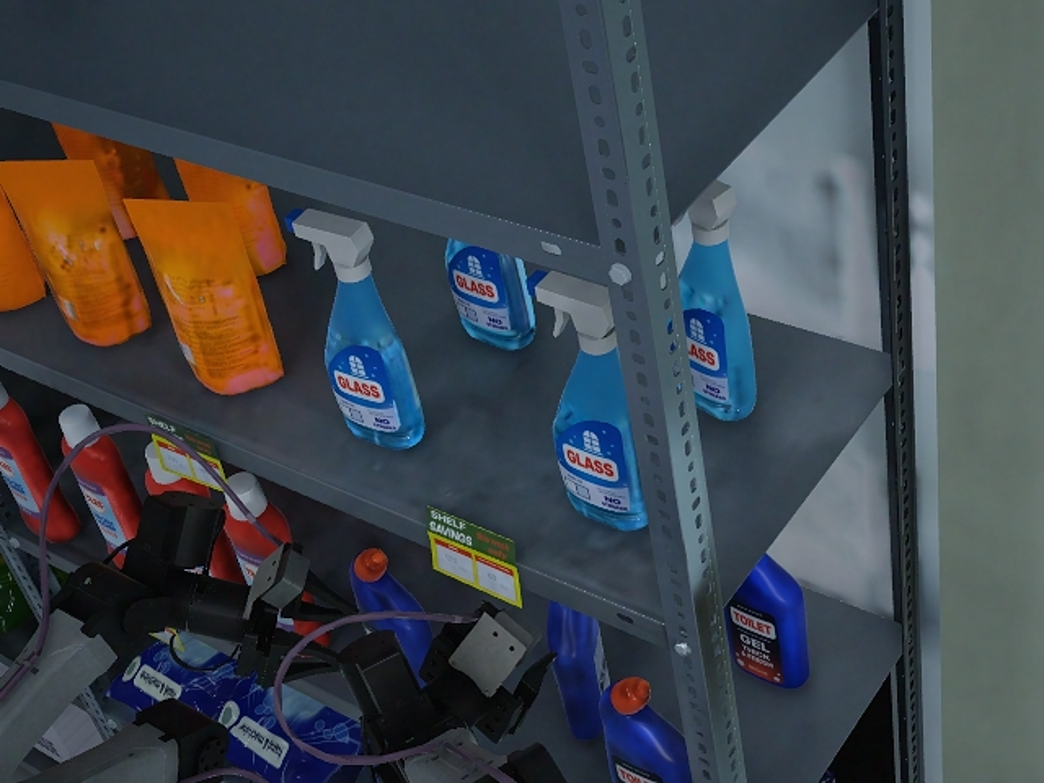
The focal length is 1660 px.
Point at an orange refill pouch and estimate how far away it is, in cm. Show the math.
Pixel: (62, 212)
Edge pixels: (41, 160), (125, 340)
Size in the image = √((125 − 41)² + (340 − 160)²) = 199 px
True size ≈ 21.5 cm
Depth = focal length × true size ÷ size in the image = 1660 × 21.5 ÷ 199 = 179.3 cm
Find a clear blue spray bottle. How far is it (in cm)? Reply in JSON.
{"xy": [392, 403], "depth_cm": 152.0}
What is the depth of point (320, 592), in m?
1.61
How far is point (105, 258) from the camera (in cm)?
171.5
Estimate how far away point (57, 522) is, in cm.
211.1
